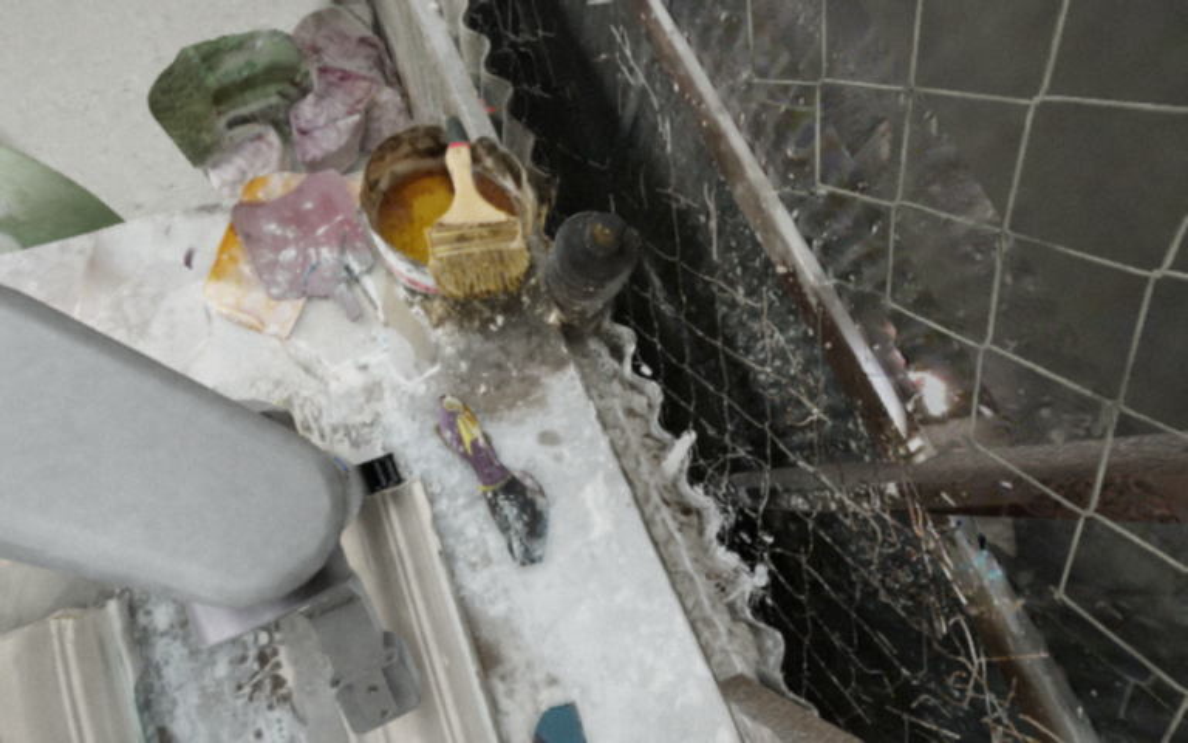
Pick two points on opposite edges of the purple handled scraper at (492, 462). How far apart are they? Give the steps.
Actual size ≈ 16.7 cm
Endpoints: (454, 394), (543, 553)
Apparent size = sqrt((543 - 454)^2 + (553 - 394)^2) = 182 px
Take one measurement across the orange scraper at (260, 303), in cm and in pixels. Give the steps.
Actual size ≈ 10.5 cm
Endpoints: (216, 257), (290, 333)
Apparent size = sqrt((290 - 216)^2 + (333 - 257)^2) = 106 px
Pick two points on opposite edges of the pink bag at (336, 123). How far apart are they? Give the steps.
Actual size ≈ 16.3 cm
Endpoints: (289, 112), (363, 130)
Apparent size = sqrt((363 - 289)^2 + (130 - 112)^2) = 76 px
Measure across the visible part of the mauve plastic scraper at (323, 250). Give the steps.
Actual size ≈ 10.7 cm
Endpoints: (258, 277), (364, 234)
Apparent size = sqrt((364 - 258)^2 + (277 - 234)^2) = 114 px
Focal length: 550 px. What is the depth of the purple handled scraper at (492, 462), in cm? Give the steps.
Depth = focal length * actual size / apparent size = 550 * 16.7 / 182 = 50.5 cm
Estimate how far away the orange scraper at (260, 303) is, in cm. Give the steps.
Depth = focal length * actual size / apparent size = 550 * 10.5 / 106 = 54.5 cm
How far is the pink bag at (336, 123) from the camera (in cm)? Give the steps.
Depth = focal length * actual size / apparent size = 550 * 16.3 / 76 = 118.0 cm
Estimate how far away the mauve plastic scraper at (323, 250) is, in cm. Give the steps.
Depth = focal length * actual size / apparent size = 550 * 10.7 / 114 = 51.6 cm
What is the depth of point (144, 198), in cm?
124.1
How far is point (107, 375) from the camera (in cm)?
17.4
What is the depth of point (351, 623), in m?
0.312
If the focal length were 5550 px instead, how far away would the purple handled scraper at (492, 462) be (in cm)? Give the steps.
Depth = focal length * actual size / apparent size = 5550 * 16.7 / 182 = 509.3 cm
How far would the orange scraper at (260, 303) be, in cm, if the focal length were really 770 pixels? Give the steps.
Depth = focal length * actual size / apparent size = 770 * 10.5 / 106 = 76.3 cm
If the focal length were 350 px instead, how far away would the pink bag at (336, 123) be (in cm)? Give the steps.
Depth = focal length * actual size / apparent size = 350 * 16.3 / 76 = 75.1 cm
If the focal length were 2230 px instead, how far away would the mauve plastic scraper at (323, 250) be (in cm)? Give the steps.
Depth = focal length * actual size / apparent size = 2230 * 10.7 / 114 = 209.3 cm
